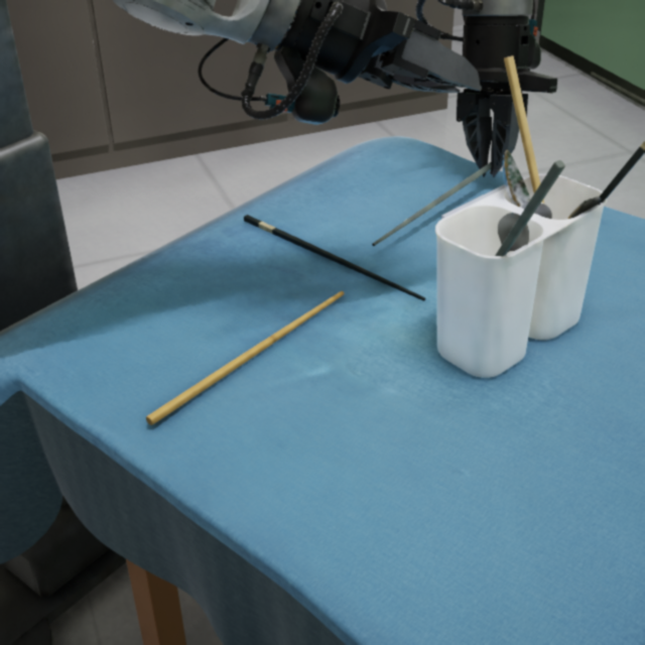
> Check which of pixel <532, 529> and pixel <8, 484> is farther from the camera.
Pixel <8, 484>
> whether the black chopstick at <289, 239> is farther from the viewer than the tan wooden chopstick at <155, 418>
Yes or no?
Yes
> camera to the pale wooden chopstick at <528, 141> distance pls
805 mm
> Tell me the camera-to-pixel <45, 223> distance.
1015 mm
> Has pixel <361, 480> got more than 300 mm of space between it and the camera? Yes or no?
Yes
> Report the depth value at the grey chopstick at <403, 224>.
963 mm
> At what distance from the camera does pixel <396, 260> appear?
947 mm
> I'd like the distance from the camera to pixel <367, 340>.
838 mm
